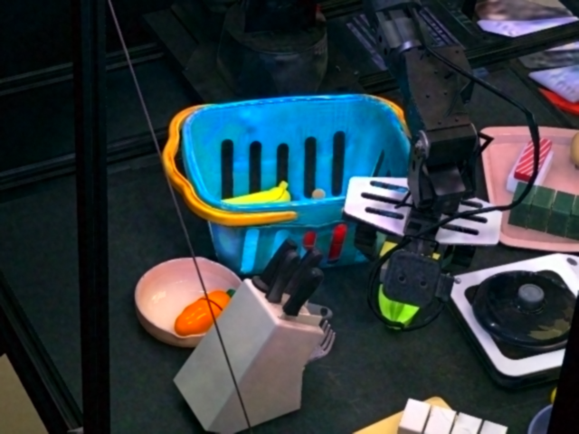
How far into the scene is the dark pot lid at (545, 311), counting from the camera?
A. 1.0 metres
B. 1.7 metres
B
The fork at (313, 357) — depth?
A. 1.6 metres
B. 3.4 metres
C. 0.7 metres
A
is the toy kitchen knife at (284, 276) further away than 1 metre from cam
A. No
B. Yes
B
